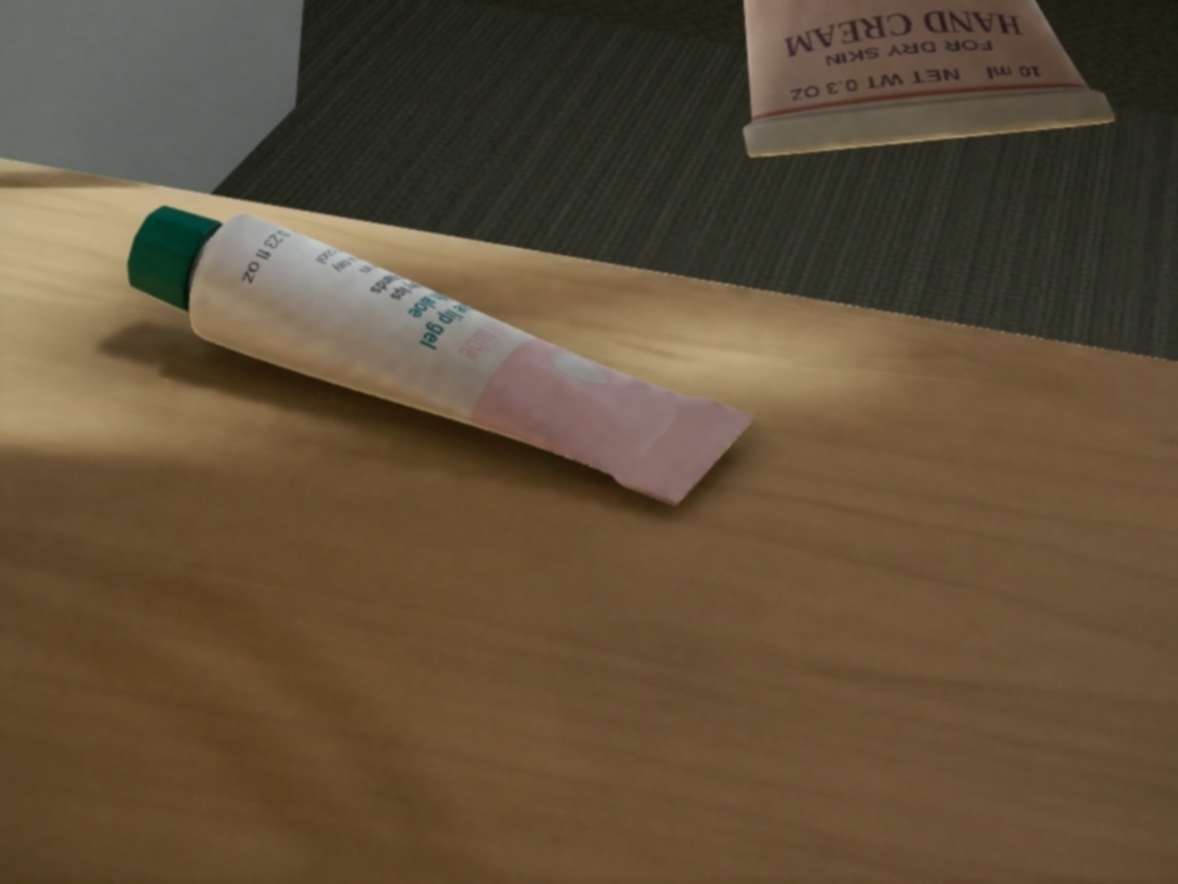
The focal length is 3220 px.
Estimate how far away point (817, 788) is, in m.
0.294
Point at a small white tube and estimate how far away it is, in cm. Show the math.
Position in the image: (296, 275)
Opposite edges: (133, 241), (716, 460)
Apparent span = sqrt((716 - 133)^2 + (460 - 241)^2) = 623 px
Actual span ≈ 7.2 cm
Distance from the camera = focal length * actual span / apparent span = 3220 * 7.2 / 623 = 37.2 cm
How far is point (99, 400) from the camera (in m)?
0.355
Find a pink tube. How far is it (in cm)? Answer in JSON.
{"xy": [921, 12], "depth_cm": 26.9}
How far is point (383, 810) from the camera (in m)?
0.281
